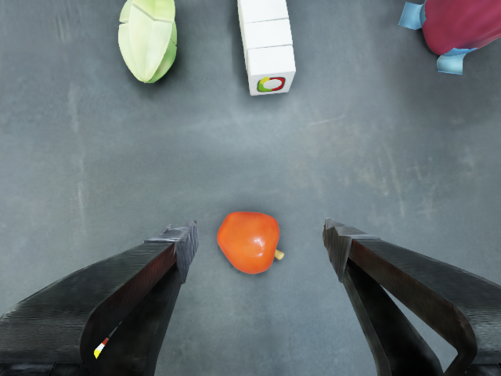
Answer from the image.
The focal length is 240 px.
Q1. TCP to the blue tape @ <452, 63>, side/vertical/depth components, in inches?
A1. Right by 7.5 inches, up by 3.1 inches and forward by 6.1 inches.

Q2. TCP to the white sushi slice @ <278, 76>, side/vertical/depth components, in inches?
A2. Right by 0.7 inches, up by 2.7 inches and forward by 4.3 inches.

Q3. TCP to pixel <68, 119>, side/vertical/depth components, in inches?
A3. Left by 6.9 inches, up by 1.2 inches and forward by 4.7 inches.

